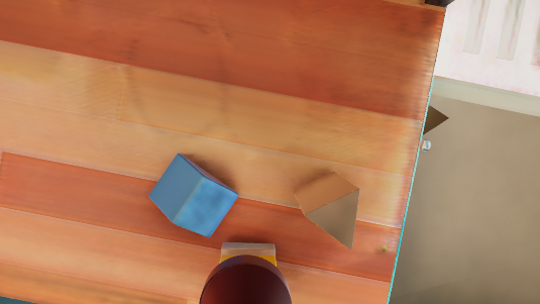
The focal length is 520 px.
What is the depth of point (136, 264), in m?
0.29
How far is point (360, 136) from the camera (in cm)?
28.5
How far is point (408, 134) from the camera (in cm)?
28.5
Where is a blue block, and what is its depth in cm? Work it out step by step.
Position in the image: (200, 198)
Opposite edges: (160, 177), (221, 219)
Size in the image = √((221 − 160)² + (219 − 177)²) = 74 px
Physical size ≈ 4.0 cm
Depth = focal length × physical size ÷ size in the image = 520 × 4.0 ÷ 74 = 28.1 cm
